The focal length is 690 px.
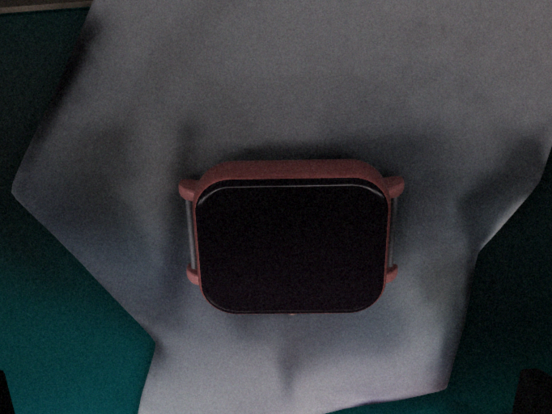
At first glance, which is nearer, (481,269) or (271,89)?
(271,89)

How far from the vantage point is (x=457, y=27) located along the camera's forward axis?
155 millimetres

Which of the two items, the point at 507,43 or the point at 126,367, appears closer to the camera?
the point at 507,43

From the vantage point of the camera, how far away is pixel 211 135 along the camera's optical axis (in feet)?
0.548

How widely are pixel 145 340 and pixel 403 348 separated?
0.244 ft

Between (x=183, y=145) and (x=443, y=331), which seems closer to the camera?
(x=183, y=145)

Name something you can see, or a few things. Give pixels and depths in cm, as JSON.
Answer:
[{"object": "pink watch case", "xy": [317, 243], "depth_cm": 16.5}]

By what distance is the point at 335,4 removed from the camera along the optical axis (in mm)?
152

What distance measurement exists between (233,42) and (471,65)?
5.4 centimetres

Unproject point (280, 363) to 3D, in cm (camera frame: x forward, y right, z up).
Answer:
(19.6, 0.1, -4.4)

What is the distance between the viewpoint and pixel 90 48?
0.519ft

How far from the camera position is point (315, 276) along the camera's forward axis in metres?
0.169

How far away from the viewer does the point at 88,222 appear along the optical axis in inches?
6.99

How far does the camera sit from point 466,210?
17.5 centimetres

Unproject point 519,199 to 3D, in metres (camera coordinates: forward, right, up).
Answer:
(0.175, 0.061, 0.002)

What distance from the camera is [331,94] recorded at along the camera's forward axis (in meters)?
0.162

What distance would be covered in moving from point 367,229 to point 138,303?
2.68 inches

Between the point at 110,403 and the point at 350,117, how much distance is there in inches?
4.61
